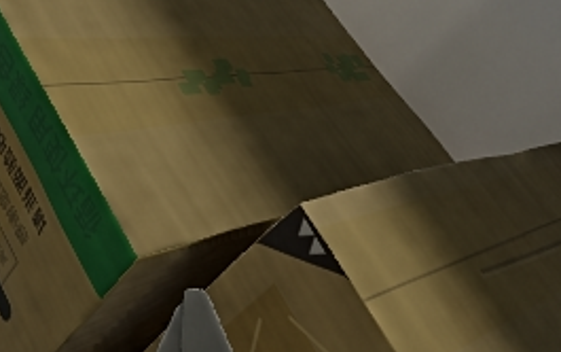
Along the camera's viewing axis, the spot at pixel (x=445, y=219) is 24.4 centimetres out.
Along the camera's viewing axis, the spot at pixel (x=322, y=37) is 39.7 centimetres out.
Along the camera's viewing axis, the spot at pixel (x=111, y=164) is 24.5 centimetres out.
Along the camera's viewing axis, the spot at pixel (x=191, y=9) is 33.5 centimetres out.
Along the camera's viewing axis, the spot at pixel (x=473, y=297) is 22.7 centimetres out.
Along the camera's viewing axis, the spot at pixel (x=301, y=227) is 20.8 centimetres out.
